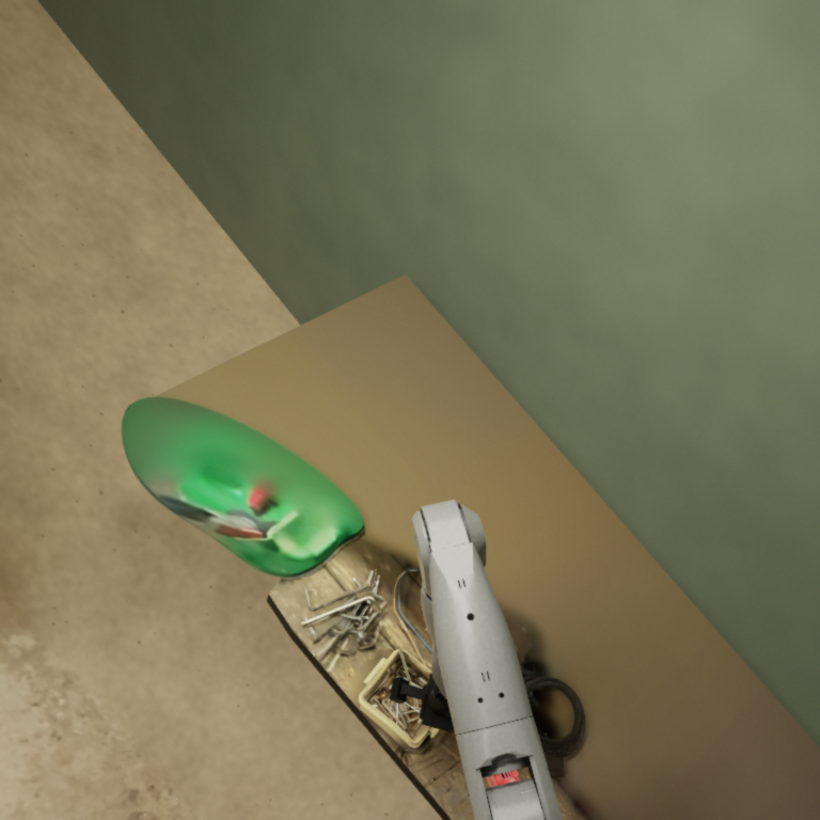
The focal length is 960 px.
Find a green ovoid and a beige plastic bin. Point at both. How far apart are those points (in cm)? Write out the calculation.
Green ovoid: at (208, 466), depth ≈ 215.0 cm
Beige plastic bin: at (367, 710), depth ≈ 200.8 cm
Gap across the image ≈ 62.1 cm
Depth gap = 215.0 - 200.8 = 14.2 cm
Straight-line distance = √(gap across the image² + depth gap²) = √(62.1² + 14.2²) = 63.7 cm
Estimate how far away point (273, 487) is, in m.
2.158
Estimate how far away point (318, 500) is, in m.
2.178
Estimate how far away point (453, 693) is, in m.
1.354
